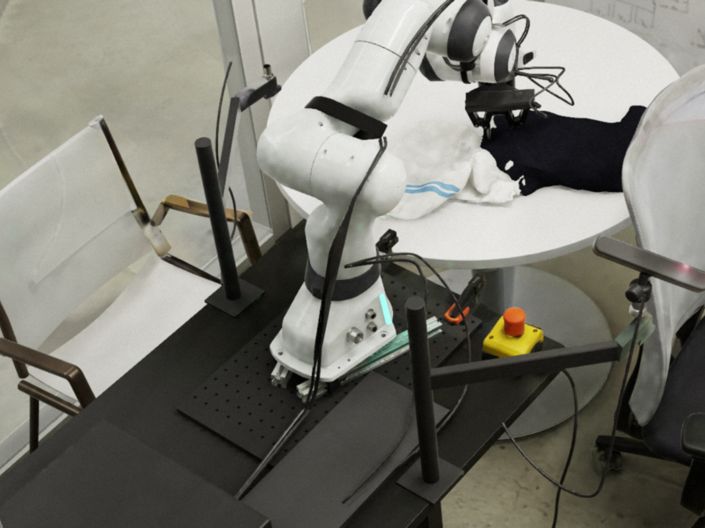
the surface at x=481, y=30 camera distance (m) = 2.49
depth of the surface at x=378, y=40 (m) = 2.40
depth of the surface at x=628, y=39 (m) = 3.43
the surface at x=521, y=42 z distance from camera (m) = 2.98
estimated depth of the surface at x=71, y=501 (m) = 2.35
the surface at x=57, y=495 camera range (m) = 2.37
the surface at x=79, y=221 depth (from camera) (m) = 3.30
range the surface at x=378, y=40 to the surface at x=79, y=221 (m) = 1.12
